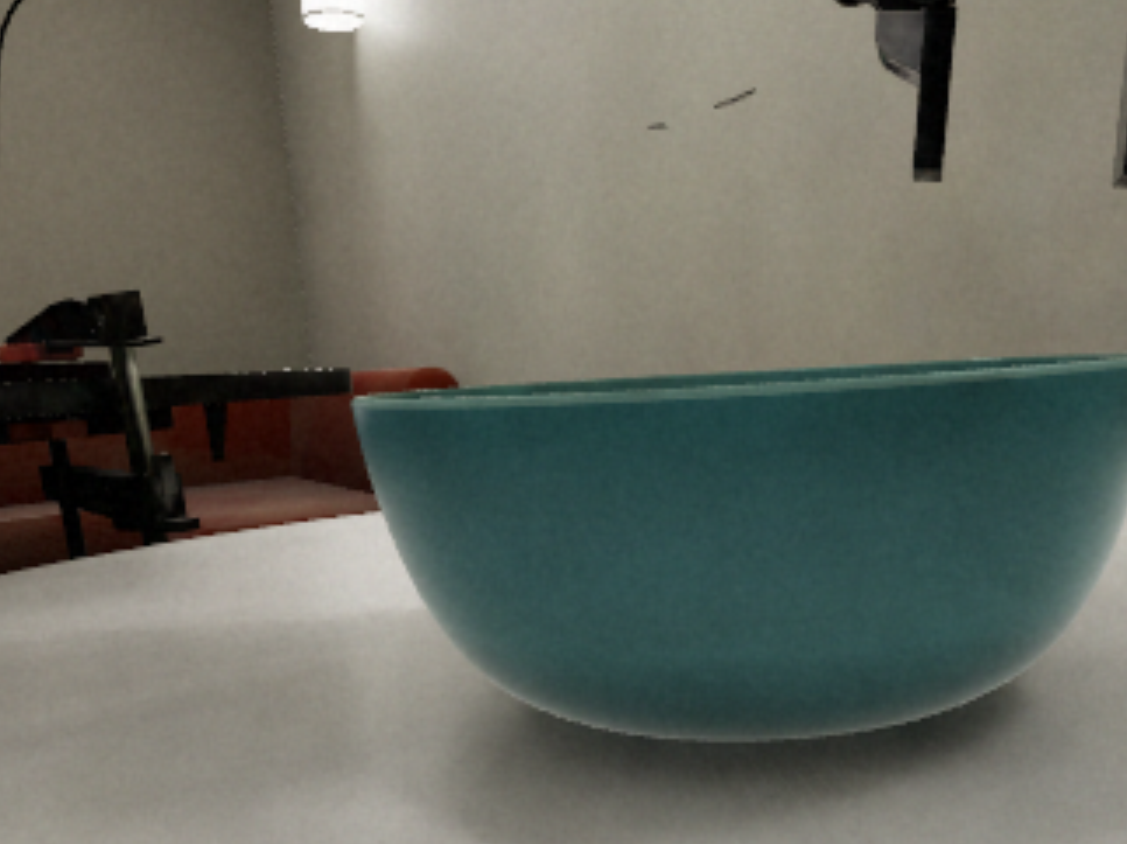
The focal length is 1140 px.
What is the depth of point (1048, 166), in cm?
132.0
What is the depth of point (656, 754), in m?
0.216
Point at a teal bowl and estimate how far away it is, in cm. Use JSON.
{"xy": [673, 614], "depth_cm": 18.4}
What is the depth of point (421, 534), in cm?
20.6
